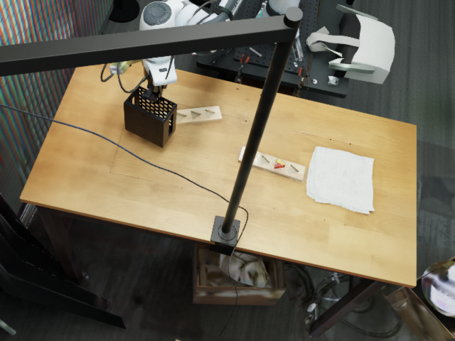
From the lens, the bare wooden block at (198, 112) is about 1.7 m away.
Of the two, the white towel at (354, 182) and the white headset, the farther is the white headset.
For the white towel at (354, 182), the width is 0.2 m.
